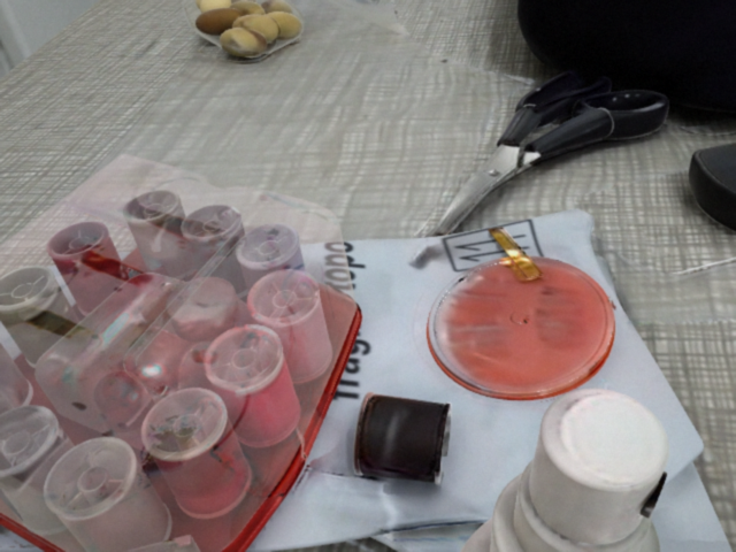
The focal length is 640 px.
Is the dark thread spool at <401, 436> less than 70 millimetres from the camera?
Answer: Nope.
Give me the range from the camera to the red disc at <473, 322>. [mm] Spell it out.
Answer: Two hundred twenty-five millimetres.
Based on this photo, what's the distance between the dark thread spool at <401, 436> and the red disc at <473, 322>? [mm] Spell it out.
Answer: Sixty-six millimetres.
